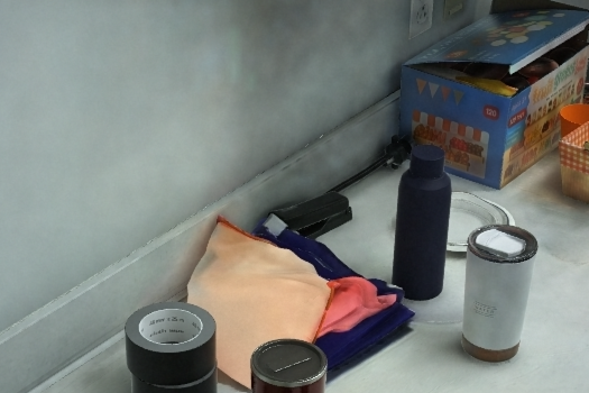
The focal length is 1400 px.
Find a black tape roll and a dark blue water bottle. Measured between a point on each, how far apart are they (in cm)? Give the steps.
Black tape roll: pixel (164, 323), depth: about 177.0 cm
Dark blue water bottle: pixel (410, 263), depth: about 192.9 cm
Difference in the image plane: about 33.9 cm
Depth difference = 192.9 - 177.0 = 15.9 cm
Distance = sqrt(difference in the image plane^2 + depth difference^2) = sqrt(33.9^2 + 15.9^2) = 37.4 cm
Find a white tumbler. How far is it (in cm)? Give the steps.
Location: (500, 296)
Edges: (464, 299), (527, 307)
Size in the image = sqrt((527 - 464)^2 + (307 - 299)^2) = 64 px
Physical size: about 8.0 cm
Depth = focal length * physical size / size in the image = 1400 * 8.0 / 64 = 175.0 cm
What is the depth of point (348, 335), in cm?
185.5
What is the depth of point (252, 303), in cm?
184.3
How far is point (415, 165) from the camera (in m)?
1.867
